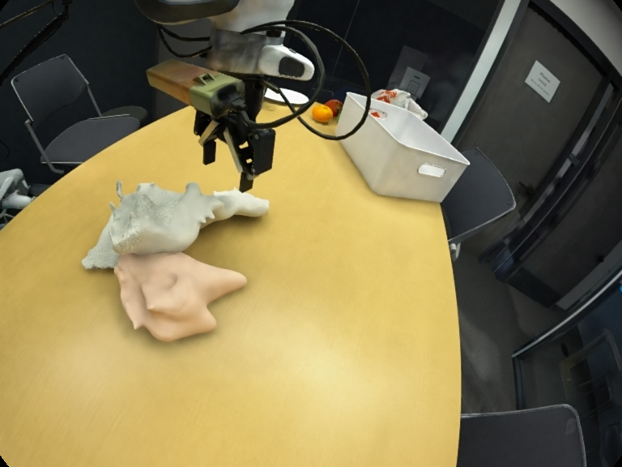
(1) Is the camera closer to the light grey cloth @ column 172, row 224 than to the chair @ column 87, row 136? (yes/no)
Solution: Yes.
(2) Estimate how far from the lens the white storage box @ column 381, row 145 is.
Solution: About 25 in.
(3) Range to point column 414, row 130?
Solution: About 34 in.
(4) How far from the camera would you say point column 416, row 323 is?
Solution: About 16 in.
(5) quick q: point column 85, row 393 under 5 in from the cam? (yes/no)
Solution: No.
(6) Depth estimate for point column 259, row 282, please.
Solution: About 15 in.
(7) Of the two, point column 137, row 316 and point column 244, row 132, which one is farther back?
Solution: Point column 244, row 132.
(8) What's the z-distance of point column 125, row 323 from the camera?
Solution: About 11 in.
